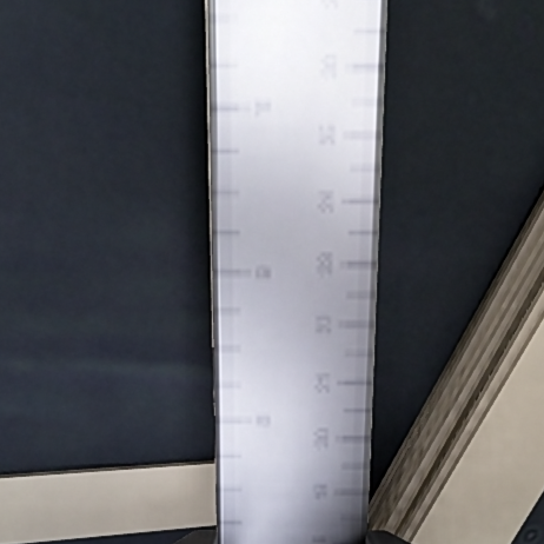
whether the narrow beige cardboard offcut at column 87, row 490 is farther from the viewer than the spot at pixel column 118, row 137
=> yes
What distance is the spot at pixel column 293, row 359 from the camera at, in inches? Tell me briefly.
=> From the lens, the spot at pixel column 293, row 359 is about 5.5 inches away.
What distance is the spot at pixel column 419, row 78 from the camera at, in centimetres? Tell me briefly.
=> Measured from the camera, the spot at pixel column 419, row 78 is 16.7 centimetres away.
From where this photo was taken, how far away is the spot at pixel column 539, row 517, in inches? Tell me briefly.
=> The distance from the camera to the spot at pixel column 539, row 517 is 8.9 inches.
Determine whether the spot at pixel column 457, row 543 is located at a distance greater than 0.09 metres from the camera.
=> yes
